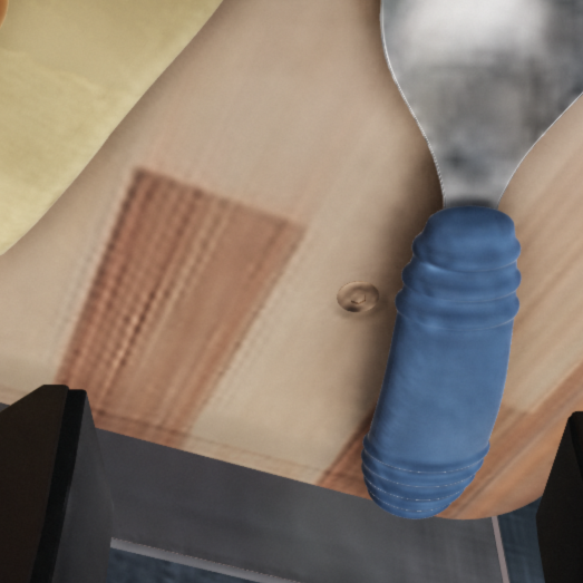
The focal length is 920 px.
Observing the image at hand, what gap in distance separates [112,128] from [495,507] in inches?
4.93

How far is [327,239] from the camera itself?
0.497ft

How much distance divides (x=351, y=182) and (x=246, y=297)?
30 mm

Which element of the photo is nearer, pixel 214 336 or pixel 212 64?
pixel 212 64

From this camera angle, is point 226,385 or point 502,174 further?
point 226,385

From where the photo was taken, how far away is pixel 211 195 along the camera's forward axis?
14.6 centimetres

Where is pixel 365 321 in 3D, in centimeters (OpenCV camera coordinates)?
(1.3, 0.5, 16.5)

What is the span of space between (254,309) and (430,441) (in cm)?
3.9

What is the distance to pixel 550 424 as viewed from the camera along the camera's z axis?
7.25 inches

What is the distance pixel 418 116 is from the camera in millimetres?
130

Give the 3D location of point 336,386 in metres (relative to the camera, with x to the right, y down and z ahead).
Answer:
(0.009, 0.018, 0.176)

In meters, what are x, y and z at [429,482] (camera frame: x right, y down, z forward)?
(0.026, 0.035, 0.169)

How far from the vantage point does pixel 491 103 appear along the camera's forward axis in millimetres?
129

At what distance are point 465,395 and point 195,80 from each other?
0.066m

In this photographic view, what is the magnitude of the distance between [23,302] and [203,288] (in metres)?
0.032

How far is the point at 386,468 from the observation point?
0.556 feet

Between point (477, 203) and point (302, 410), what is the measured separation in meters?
0.063

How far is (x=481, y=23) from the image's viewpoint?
0.405 ft

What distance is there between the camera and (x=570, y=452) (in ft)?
0.321

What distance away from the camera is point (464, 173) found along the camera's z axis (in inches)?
5.28
